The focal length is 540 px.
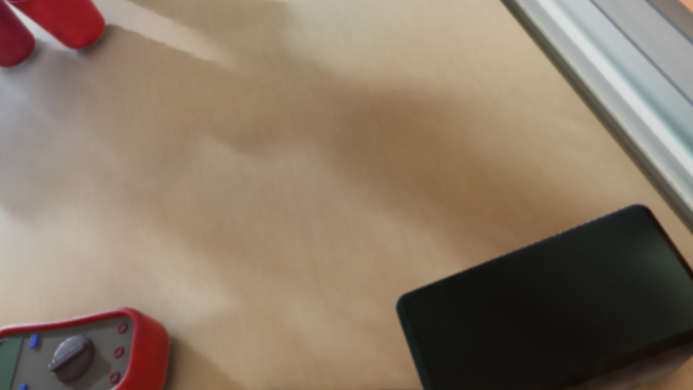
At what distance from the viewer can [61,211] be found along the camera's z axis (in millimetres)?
535

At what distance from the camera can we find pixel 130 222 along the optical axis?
1.650ft

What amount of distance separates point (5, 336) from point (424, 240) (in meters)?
0.333

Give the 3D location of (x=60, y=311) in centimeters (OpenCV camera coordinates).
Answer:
(-24.7, 10.0, 47.6)

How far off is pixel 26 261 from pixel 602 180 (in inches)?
20.01

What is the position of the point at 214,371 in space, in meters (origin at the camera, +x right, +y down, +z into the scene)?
(-0.098, 0.132, 0.407)

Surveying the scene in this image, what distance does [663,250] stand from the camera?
25.7 centimetres

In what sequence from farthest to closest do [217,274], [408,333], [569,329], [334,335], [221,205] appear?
1. [221,205]
2. [217,274]
3. [334,335]
4. [408,333]
5. [569,329]

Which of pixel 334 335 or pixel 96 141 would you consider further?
pixel 96 141

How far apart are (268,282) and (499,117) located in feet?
0.761

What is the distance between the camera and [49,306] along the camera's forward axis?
48.2 centimetres

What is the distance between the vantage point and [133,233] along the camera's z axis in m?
0.496

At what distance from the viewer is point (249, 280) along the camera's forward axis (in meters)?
0.437

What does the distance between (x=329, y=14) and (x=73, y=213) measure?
322 millimetres

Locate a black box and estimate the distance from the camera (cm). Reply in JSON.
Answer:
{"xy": [610, 324], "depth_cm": 24.8}

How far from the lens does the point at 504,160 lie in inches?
16.68

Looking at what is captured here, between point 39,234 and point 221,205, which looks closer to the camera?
point 221,205

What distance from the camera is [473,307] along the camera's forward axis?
27.1cm
